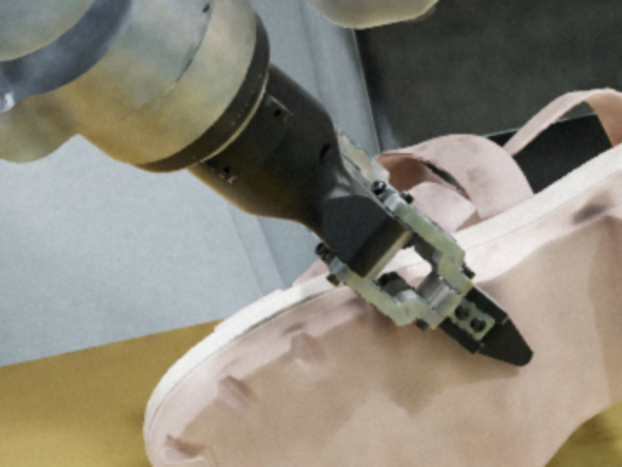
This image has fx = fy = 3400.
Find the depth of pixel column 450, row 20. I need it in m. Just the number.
1.62
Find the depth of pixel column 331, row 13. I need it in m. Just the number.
1.40
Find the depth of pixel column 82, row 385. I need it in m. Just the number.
1.48
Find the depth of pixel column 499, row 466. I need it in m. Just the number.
1.32
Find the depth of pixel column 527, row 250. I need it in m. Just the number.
1.29
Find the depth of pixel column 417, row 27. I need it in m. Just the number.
1.61
